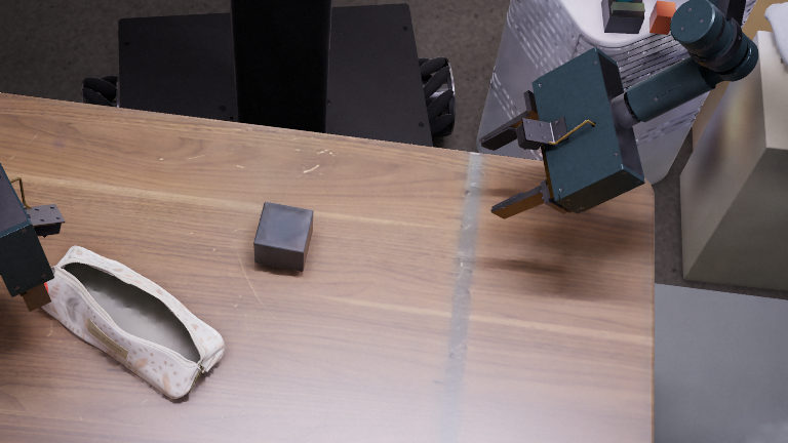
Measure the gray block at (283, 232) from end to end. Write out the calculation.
True span ≈ 7.2 cm
Opposite edges: (277, 267), (289, 206)
Apparent span = √((289 − 277)² + (267 − 206)²) = 62 px
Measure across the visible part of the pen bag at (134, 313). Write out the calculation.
True span ≈ 9.0 cm
Opposite edges: (109, 355), (154, 283)
Apparent span = √((154 − 109)² + (355 − 283)²) = 85 px
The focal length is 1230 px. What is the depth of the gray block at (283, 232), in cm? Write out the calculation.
Distance from the camera = focal length × true span ÷ apparent span = 1230 × 7.2 ÷ 62 = 142.8 cm
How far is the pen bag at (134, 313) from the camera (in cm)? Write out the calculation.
Distance from the camera = focal length × true span ÷ apparent span = 1230 × 9.0 ÷ 85 = 130.2 cm
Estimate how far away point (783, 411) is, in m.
1.961
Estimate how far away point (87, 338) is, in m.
1.315
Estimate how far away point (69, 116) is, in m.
1.459
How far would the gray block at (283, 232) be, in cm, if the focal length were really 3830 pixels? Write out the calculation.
Distance from the camera = focal length × true span ÷ apparent span = 3830 × 7.2 ÷ 62 = 444.8 cm
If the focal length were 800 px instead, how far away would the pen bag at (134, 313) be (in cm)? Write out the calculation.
Distance from the camera = focal length × true span ÷ apparent span = 800 × 9.0 ÷ 85 = 84.7 cm
